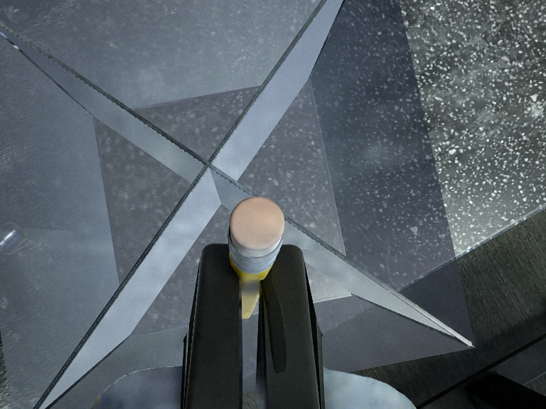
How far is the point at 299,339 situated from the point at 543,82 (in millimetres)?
339

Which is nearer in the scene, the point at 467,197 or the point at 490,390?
the point at 467,197

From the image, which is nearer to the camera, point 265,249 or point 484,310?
point 265,249

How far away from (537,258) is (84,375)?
4.171 ft

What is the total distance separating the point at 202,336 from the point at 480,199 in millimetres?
298

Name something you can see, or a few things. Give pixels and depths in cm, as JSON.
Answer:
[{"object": "yellow pencil", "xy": [266, 239], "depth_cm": 5.1}]

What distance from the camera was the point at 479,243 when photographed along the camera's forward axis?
0.319 metres

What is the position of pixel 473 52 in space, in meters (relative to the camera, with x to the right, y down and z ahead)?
(0.138, -0.105, 0.331)

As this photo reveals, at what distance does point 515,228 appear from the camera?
1226mm

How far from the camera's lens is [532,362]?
110.5cm

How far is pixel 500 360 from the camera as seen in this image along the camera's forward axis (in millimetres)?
1112

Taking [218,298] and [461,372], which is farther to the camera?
[461,372]

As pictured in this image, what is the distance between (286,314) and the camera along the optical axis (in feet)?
0.229

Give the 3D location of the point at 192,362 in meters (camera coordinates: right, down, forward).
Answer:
(-0.011, 0.021, 0.061)

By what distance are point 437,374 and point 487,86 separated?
102.1 cm

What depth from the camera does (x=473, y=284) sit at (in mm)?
1205

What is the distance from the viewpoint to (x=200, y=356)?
6.1 cm

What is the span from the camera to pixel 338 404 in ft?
0.201
